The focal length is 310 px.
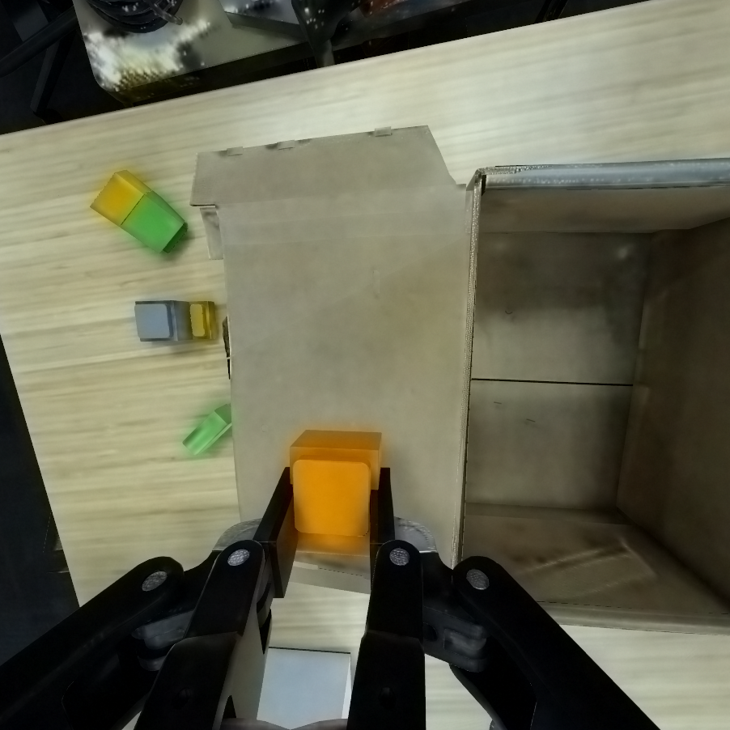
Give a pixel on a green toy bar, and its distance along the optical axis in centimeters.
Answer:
(219, 421), 26.3 centimeters

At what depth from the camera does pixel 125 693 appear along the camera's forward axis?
7.3 centimetres

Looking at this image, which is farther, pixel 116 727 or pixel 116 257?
pixel 116 257

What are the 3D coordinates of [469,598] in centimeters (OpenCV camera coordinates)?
(2.4, 5.2, 6.9)

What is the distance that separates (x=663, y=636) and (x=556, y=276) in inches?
13.52

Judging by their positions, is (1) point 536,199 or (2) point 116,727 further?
(1) point 536,199

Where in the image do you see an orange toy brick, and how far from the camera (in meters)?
(326, 480), 0.105 meters

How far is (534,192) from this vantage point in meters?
0.139

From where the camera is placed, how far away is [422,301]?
15.1 cm

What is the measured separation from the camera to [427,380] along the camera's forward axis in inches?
6.15

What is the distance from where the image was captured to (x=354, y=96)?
0.766 ft

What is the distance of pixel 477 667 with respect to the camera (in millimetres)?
72

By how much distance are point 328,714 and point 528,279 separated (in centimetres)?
39.7

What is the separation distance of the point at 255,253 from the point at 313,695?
0.371 metres

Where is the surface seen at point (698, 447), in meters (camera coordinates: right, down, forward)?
(0.209, 0.051, 0.185)

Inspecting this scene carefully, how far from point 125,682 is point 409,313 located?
150 mm

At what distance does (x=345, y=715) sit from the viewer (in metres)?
0.284

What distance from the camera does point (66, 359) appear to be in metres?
0.294

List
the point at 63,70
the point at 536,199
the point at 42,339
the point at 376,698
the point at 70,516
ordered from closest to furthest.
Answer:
the point at 376,698 → the point at 536,199 → the point at 42,339 → the point at 70,516 → the point at 63,70
